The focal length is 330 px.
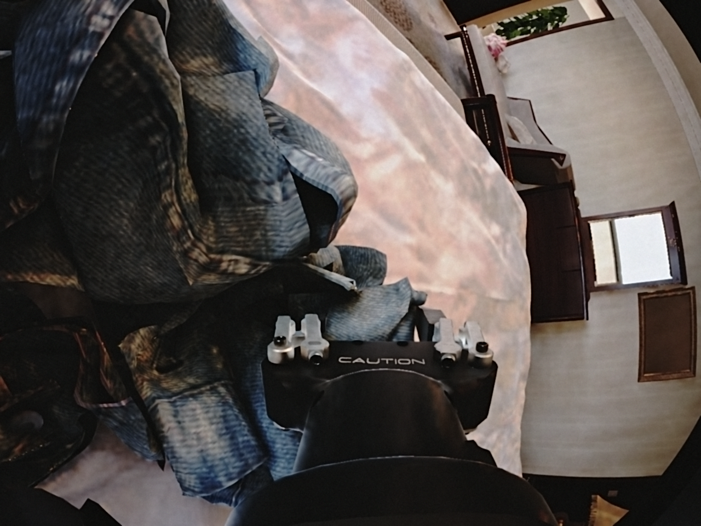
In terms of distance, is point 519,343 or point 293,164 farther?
point 519,343

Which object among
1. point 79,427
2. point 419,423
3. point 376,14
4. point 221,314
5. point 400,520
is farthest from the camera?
point 376,14

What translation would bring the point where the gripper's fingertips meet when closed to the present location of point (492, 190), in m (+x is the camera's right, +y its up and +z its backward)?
(0.374, 0.232, -0.600)

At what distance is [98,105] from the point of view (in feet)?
0.237

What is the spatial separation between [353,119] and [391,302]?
26.4 cm

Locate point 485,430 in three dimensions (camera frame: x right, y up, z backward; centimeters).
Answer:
(34.0, -42.3, -70.7)

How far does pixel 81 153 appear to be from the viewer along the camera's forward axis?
8.2 centimetres

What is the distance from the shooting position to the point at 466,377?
0.108m

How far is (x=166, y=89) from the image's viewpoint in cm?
8.7

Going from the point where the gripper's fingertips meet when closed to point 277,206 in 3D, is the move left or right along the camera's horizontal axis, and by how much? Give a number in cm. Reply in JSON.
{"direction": "left", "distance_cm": 4.8}

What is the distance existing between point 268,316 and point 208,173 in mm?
94

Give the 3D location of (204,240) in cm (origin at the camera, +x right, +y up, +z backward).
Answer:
(-6.3, 1.0, -13.3)

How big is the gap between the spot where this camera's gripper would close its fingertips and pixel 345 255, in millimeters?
43

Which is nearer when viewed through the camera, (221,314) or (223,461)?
(223,461)

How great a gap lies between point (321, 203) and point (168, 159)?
0.084 metres

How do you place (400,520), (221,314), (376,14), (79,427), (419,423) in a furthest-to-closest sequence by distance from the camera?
(376,14)
(221,314)
(79,427)
(419,423)
(400,520)

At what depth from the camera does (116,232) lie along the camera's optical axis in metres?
0.104

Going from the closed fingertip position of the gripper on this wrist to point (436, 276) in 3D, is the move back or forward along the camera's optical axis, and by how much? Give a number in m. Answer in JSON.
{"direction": "forward", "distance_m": 0.260}

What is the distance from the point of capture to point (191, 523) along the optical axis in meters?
0.153

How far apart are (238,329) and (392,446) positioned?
14.3 centimetres

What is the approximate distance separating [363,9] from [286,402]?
3.497ft

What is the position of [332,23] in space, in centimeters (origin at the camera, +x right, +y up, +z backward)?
(-2.5, 32.7, -36.6)

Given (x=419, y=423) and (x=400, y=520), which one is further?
(x=419, y=423)

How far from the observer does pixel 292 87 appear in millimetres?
284

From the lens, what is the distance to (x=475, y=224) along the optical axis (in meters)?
0.686

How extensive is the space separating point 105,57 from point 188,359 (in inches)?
5.59

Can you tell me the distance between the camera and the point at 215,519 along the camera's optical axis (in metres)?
0.167
